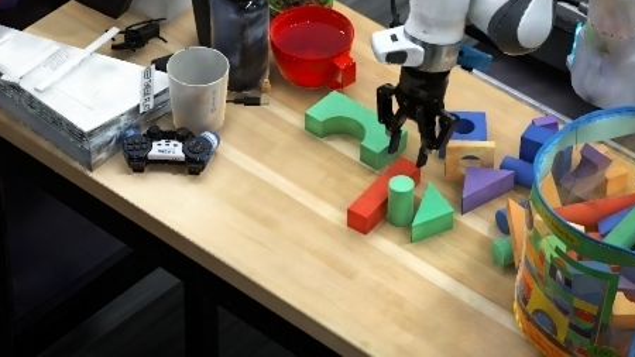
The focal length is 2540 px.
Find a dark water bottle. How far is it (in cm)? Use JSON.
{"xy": [247, 67], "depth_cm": 407.5}
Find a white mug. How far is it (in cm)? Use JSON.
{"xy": [201, 82], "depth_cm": 405.9}
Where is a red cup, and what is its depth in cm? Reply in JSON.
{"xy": [322, 47], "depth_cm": 413.6}
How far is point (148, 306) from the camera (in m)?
5.229
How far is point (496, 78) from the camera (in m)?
4.328
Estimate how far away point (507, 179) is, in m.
3.915
